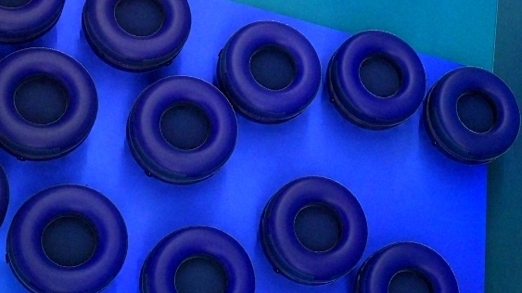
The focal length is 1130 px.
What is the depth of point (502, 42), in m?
1.024
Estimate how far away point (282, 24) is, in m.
0.888
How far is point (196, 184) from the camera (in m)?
0.862
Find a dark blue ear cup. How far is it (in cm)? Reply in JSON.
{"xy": [44, 116], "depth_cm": 80.5}
